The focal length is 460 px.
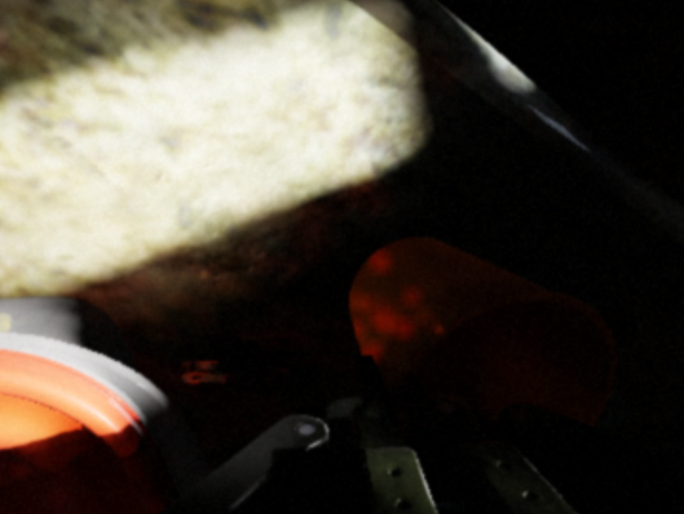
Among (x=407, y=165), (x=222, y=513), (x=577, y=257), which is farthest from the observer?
(x=577, y=257)

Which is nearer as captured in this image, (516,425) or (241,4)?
(516,425)

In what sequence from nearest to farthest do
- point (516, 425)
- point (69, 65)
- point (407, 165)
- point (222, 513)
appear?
point (222, 513)
point (516, 425)
point (69, 65)
point (407, 165)

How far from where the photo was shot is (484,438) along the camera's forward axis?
4.31 inches

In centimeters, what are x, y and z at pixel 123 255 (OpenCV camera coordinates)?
(-9.7, -0.1, 19.9)

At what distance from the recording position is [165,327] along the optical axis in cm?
21.8

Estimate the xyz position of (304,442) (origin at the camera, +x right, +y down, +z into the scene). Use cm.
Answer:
(-0.9, 4.3, 10.7)

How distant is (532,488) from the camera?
0.09 meters

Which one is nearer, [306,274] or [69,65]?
[69,65]

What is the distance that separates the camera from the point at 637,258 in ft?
0.90

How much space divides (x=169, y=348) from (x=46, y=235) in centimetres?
7.5

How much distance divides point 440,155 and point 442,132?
0.034 ft

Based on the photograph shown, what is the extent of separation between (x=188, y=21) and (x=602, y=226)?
0.23 metres

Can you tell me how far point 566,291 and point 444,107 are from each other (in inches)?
5.29

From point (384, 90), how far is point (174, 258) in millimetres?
119

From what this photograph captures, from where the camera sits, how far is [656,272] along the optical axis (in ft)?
0.93

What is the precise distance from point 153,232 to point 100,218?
0.02 meters

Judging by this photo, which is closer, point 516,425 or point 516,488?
point 516,488

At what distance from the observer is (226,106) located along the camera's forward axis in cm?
18.7

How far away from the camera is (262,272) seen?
0.22m

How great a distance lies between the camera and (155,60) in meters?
0.17

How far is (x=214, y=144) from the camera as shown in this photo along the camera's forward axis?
0.627 feet

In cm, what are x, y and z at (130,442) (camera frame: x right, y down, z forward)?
(-6.0, 5.3, 12.8)
